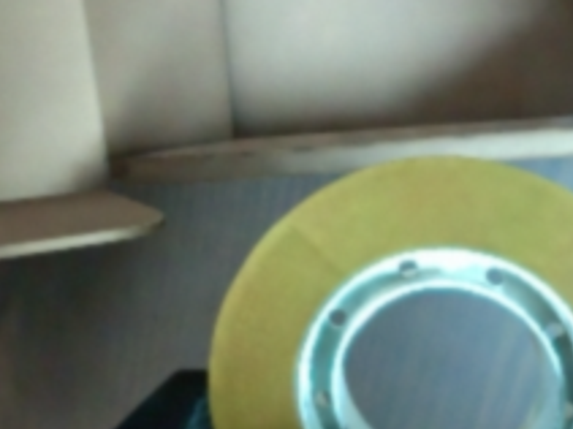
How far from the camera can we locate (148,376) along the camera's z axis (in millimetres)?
270

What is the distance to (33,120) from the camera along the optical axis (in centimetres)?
15.0

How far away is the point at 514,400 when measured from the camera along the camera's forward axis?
25.1cm

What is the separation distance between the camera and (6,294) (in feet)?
0.899

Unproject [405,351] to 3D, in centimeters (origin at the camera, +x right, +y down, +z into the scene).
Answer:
(4.1, 4.6, 25.5)

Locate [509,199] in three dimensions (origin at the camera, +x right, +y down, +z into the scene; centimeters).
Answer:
(2.5, -0.2, 8.5)

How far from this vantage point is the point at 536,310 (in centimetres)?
9.1

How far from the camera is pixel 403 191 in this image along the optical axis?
0.284 ft

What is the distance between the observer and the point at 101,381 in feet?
0.895

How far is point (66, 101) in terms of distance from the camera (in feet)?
0.502

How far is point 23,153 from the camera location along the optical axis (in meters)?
0.149
